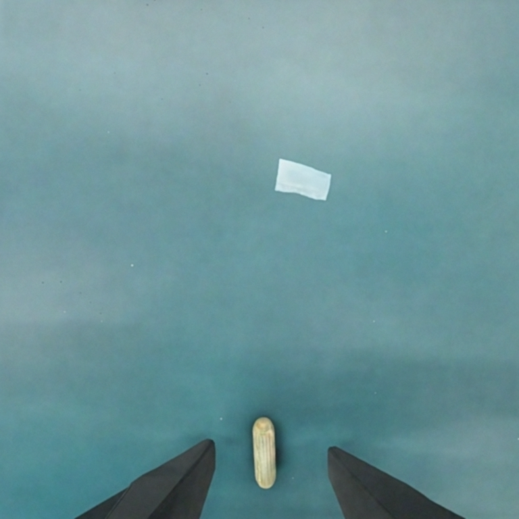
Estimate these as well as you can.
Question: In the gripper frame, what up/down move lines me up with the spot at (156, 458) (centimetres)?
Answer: down by 1.1 cm

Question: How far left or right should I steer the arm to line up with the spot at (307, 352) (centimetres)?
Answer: right by 1.4 cm

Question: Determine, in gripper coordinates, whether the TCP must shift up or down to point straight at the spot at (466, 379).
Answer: up

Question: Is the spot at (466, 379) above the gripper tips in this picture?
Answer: yes

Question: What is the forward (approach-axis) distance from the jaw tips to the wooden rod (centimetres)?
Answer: 0.5 cm

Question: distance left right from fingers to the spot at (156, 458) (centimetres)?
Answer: left by 4.5 cm

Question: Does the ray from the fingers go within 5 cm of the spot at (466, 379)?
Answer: no

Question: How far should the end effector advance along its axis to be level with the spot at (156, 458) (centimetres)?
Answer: 1.3 cm

